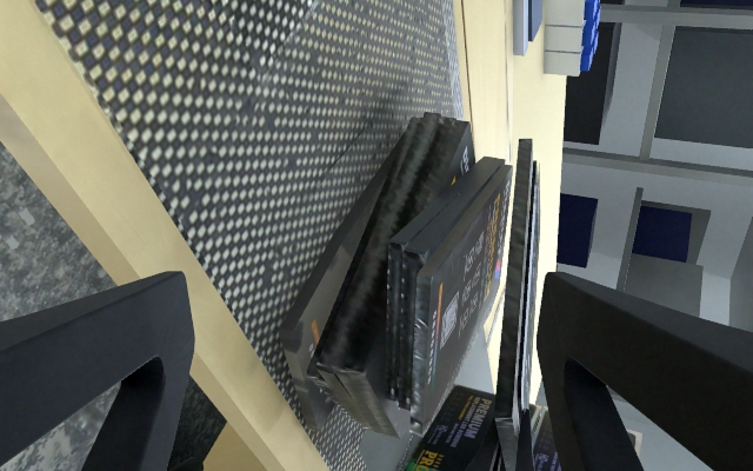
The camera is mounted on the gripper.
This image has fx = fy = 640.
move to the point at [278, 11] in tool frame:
left 4.2 centimeters; up 1.7 centimeters; forward 21.1 centimeters
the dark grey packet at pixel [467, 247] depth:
35.3 centimeters
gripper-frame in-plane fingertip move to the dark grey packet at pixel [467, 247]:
right 5.2 centimeters; down 10.9 centimeters
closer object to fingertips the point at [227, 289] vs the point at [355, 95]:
the point at [227, 289]
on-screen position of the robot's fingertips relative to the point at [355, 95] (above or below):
below
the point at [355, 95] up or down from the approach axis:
down
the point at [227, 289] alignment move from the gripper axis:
left 6.5 centimeters; down 9.4 centimeters
